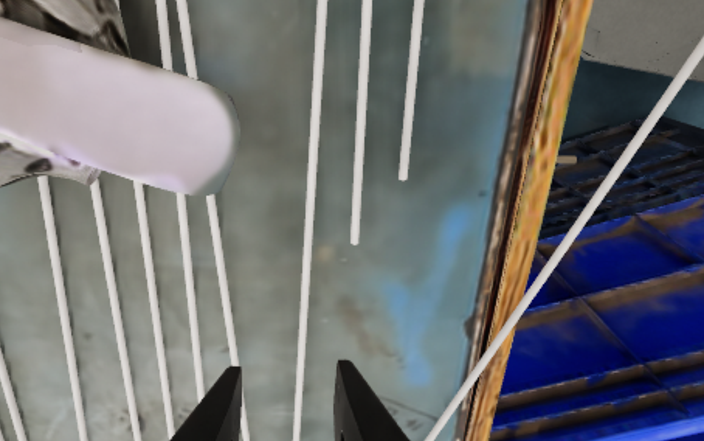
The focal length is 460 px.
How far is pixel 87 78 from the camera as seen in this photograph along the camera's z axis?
0.078 metres

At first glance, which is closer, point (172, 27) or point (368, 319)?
point (172, 27)

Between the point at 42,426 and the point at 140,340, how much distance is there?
0.191 feet

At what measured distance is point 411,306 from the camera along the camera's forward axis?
157mm

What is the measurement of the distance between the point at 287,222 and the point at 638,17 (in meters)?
0.762

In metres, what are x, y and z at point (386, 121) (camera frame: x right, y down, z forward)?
(0.009, -0.028, 0.128)

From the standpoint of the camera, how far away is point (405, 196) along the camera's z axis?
13.9 centimetres

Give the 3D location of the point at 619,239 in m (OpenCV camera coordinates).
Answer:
(0.387, 0.025, 0.725)

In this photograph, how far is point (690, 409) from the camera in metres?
0.484

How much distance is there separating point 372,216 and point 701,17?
2.647 ft

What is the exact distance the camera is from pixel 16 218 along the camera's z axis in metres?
0.129

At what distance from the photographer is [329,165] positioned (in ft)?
0.434

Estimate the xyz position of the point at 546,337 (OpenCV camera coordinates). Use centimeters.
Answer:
(23.3, 14.0, 60.1)

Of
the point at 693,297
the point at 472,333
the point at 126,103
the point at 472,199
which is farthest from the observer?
the point at 693,297

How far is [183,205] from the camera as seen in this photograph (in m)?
0.130

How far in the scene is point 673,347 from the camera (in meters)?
0.547

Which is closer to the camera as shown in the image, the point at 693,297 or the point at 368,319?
the point at 368,319

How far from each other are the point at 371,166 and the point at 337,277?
39 mm

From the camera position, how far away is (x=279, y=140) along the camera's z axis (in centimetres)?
12.7

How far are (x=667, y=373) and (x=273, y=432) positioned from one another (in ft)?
1.627

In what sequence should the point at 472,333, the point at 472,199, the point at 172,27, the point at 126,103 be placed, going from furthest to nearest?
the point at 472,333, the point at 472,199, the point at 172,27, the point at 126,103

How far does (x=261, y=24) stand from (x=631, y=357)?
56.5 cm

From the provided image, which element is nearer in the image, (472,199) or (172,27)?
(172,27)
